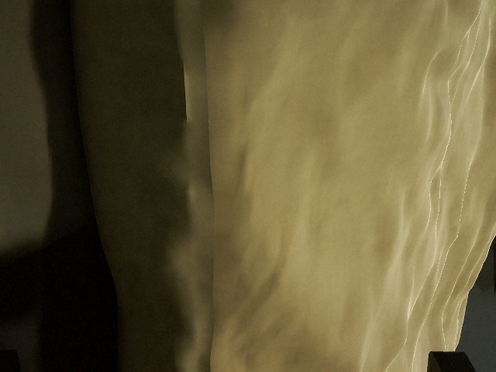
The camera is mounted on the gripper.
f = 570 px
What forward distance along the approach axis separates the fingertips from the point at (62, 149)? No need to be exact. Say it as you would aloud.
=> One centimetre.
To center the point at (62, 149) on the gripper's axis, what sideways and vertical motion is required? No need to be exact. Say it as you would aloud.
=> Left four centimetres, up five centimetres.
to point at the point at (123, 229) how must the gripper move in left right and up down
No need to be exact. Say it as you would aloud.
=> Left two centimetres, up three centimetres.
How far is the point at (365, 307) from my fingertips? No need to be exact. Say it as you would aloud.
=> Five centimetres.
